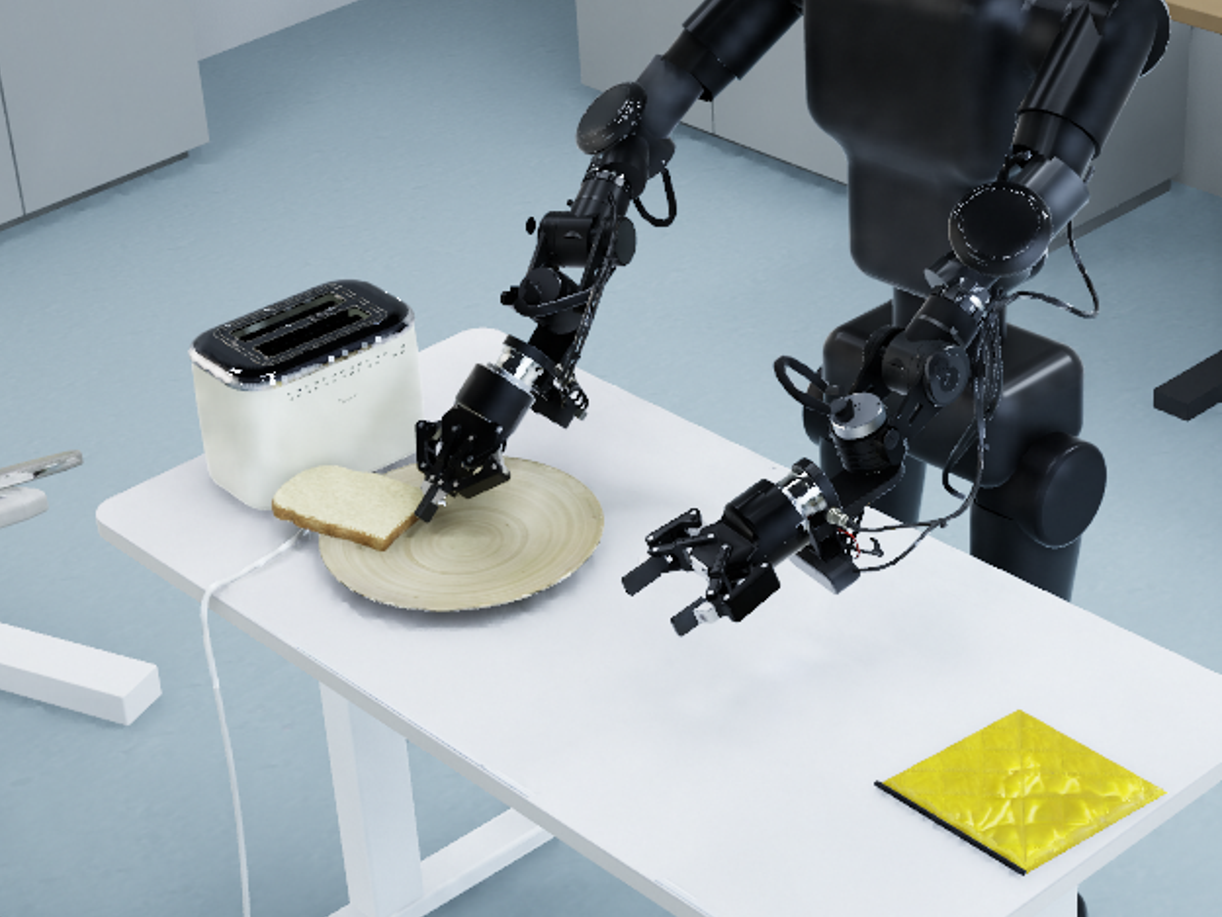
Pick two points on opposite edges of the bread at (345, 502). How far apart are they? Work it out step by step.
Actual size ≈ 15.1 cm
Opposite edges: (283, 484), (415, 523)
Size in pixels = √((415 − 283)² + (523 − 484)²) = 138 px
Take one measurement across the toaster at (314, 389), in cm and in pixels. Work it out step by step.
Actual size ≈ 25.5 cm
Opposite edges: (201, 431), (418, 351)
Size in pixels = √((418 − 201)² + (431 − 351)²) = 231 px
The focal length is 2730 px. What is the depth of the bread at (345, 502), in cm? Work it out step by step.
Depth = focal length × actual size / size in pixels = 2730 × 15.1 / 138 = 298.7 cm
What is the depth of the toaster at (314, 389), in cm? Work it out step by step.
Depth = focal length × actual size / size in pixels = 2730 × 25.5 / 231 = 301.4 cm
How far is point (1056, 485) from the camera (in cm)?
296.2
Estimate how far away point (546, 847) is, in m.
3.63
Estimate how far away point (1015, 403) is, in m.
2.94
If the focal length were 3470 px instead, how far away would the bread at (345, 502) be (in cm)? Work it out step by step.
Depth = focal length × actual size / size in pixels = 3470 × 15.1 / 138 = 379.7 cm
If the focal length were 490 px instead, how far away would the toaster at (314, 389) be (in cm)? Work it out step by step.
Depth = focal length × actual size / size in pixels = 490 × 25.5 / 231 = 54.1 cm
